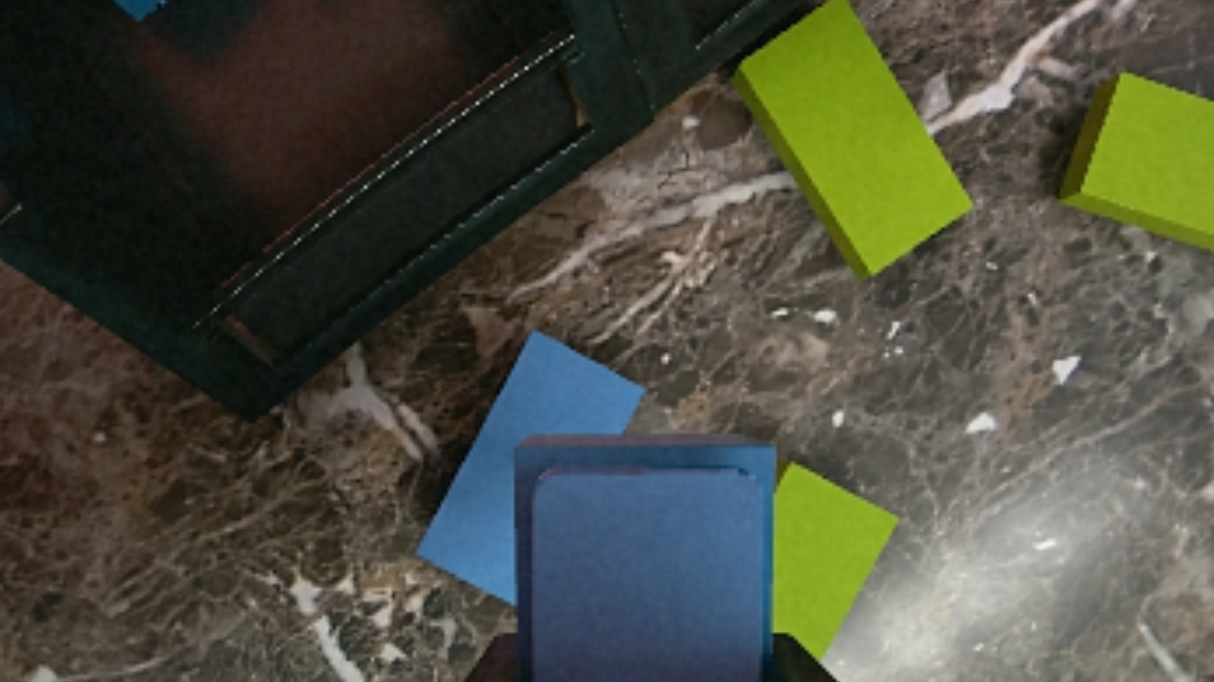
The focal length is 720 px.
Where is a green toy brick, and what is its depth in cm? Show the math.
Location: (837, 145)
Endpoints: (784, 33), (918, 244)
Size in the image = sqrt((918 - 784)^2 + (244 - 33)^2) = 250 px
True size: about 6.3 cm
Depth = focal length * true size / size in the image = 720 * 6.3 / 250 = 18.1 cm
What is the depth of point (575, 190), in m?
0.197
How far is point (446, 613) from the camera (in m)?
0.205
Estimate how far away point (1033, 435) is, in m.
0.204
